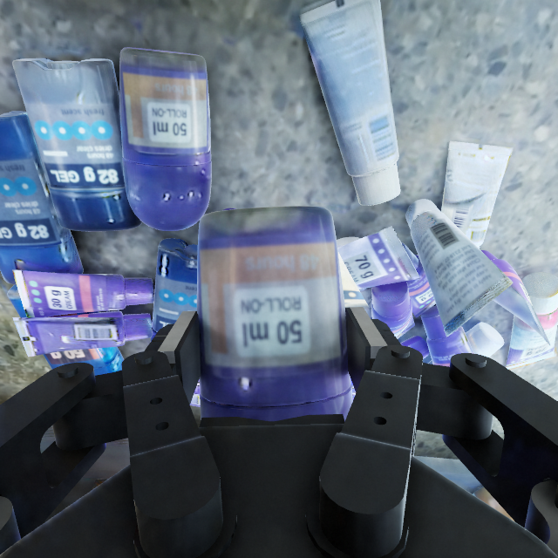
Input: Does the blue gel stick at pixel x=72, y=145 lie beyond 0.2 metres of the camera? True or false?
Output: true
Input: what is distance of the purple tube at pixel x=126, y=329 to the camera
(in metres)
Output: It's roughly 0.335 metres from the lens.
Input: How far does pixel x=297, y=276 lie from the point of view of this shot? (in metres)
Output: Roughly 0.134 metres.
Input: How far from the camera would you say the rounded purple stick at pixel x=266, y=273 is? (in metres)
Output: 0.133 metres or so.
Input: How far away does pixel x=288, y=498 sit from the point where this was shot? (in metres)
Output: It's roughly 0.065 metres from the lens.
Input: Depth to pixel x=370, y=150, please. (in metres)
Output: Approximately 0.262 metres.
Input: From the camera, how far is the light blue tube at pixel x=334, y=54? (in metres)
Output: About 0.251 metres from the camera.
